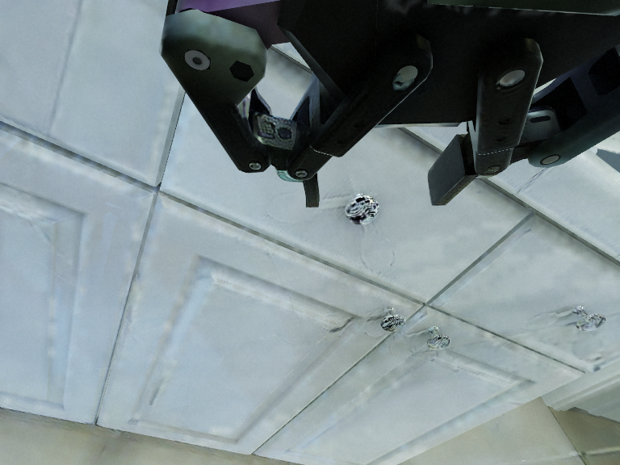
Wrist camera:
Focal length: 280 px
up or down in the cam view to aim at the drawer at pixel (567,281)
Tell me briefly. Down, as the camera sees it.
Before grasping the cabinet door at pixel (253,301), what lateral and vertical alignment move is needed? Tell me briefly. Roughly 4.5in to the left and 1.7in down.
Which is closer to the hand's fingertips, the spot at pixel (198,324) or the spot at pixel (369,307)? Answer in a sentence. The spot at pixel (369,307) is closer.
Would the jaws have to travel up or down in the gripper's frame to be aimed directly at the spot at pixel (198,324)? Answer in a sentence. It's down in the gripper's frame.
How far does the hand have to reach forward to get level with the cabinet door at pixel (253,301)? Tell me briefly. About 8.6in, forward only.
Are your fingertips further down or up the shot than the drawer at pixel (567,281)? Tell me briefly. In the shot, the fingertips appear further up.
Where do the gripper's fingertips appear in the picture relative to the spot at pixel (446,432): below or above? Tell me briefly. In the picture, the gripper's fingertips are above the spot at pixel (446,432).
